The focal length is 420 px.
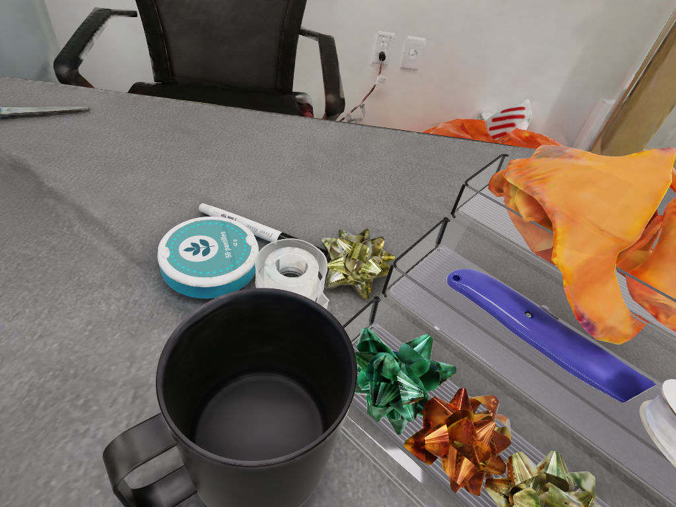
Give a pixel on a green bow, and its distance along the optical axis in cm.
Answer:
[391, 375], 24.8 cm

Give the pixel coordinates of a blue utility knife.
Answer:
(584, 360)

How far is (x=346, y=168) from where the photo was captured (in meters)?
0.485

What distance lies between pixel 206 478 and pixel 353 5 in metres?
1.675

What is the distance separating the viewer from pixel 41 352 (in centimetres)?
27.7

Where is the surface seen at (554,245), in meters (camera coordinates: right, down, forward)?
(0.131, -0.005, 0.253)

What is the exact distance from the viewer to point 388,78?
1.694m

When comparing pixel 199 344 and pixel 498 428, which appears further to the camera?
pixel 498 428

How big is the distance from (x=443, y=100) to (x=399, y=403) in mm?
1721

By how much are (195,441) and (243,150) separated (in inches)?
13.46

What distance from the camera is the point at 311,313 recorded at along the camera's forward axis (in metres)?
0.207

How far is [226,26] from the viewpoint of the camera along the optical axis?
1.094 m

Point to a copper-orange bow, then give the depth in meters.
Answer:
(455, 428), 0.236 meters

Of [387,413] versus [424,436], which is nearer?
[424,436]

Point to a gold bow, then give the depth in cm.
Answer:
(360,255), 33.9 cm

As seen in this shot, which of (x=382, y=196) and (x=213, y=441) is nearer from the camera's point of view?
(x=213, y=441)

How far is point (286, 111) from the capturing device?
1112 mm

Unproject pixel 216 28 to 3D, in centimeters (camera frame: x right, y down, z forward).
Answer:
(-31.9, -59.0, 109.5)

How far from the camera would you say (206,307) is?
194mm

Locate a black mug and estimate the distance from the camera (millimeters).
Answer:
(277, 416), 233 millimeters

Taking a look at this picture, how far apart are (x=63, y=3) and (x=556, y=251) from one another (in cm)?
195.4

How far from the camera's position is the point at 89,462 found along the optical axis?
23.5 cm
